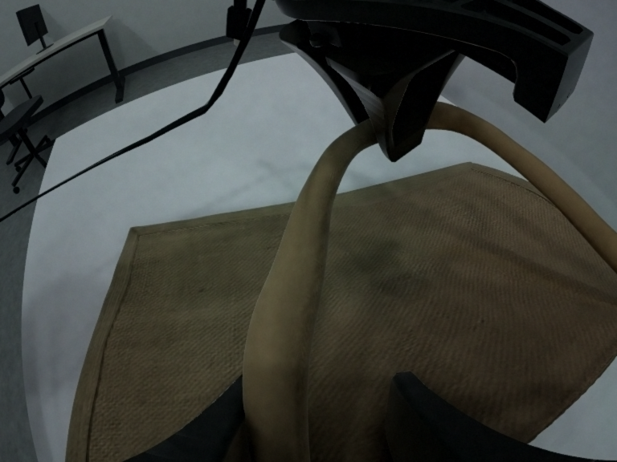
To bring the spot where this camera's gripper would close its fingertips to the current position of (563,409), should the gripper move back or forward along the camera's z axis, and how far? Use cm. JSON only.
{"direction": "back", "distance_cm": 2.2}

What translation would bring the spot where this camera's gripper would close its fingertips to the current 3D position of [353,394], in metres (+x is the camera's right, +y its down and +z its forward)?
(0.011, 0.010, 0.020)

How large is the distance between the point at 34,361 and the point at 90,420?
0.589 feet

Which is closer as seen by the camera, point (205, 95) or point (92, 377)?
point (92, 377)

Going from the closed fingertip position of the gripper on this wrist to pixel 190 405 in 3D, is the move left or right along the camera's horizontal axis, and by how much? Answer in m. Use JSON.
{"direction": "left", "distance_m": 0.057}

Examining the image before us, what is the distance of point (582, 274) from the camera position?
0.402 feet

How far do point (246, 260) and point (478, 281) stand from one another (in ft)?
0.522

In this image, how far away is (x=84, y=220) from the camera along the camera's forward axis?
0.883 feet

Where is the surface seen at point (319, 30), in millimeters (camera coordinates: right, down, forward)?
(4, -67, 82)

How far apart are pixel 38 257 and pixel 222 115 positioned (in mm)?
307

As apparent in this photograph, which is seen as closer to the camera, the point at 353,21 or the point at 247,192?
the point at 353,21

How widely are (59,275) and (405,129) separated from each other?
0.336 m

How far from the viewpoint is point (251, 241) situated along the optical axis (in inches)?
8.98

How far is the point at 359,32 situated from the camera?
7.6cm

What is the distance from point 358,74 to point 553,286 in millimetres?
154

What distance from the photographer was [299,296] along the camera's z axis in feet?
0.227

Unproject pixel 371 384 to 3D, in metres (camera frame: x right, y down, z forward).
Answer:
(0.024, 0.058, 0.099)

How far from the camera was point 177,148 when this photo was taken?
0.336m

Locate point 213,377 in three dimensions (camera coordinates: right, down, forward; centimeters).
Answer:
(-4.5, 6.9, 12.0)

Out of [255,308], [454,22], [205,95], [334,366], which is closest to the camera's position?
[454,22]

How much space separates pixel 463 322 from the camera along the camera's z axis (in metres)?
0.120

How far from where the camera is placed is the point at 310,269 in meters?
0.076

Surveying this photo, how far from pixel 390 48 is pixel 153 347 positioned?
0.174m

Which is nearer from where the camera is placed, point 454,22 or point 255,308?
point 454,22

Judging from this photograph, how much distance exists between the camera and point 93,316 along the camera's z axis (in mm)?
204

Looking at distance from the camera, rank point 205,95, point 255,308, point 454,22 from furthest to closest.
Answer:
point 205,95 > point 255,308 > point 454,22

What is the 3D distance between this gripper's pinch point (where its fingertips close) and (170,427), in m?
0.074
